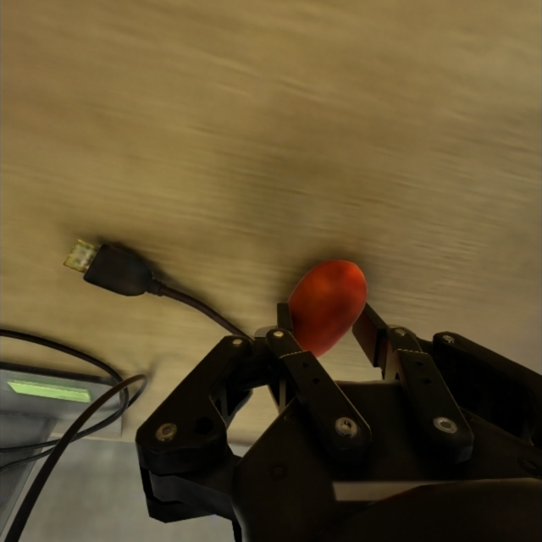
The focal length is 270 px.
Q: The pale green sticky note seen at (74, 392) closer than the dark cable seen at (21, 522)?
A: no
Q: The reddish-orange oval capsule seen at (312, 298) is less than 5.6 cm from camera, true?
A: no
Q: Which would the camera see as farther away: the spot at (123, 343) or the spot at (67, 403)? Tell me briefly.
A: The spot at (67, 403) is the more distant one.
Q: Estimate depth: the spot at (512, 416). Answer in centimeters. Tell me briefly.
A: Estimated at 10.2 cm.
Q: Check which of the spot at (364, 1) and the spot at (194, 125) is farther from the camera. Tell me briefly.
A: The spot at (194, 125) is the more distant one.
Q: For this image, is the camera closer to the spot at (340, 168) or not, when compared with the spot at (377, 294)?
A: yes
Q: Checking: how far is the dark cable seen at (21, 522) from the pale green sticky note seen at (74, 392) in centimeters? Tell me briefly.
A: 16.7 cm
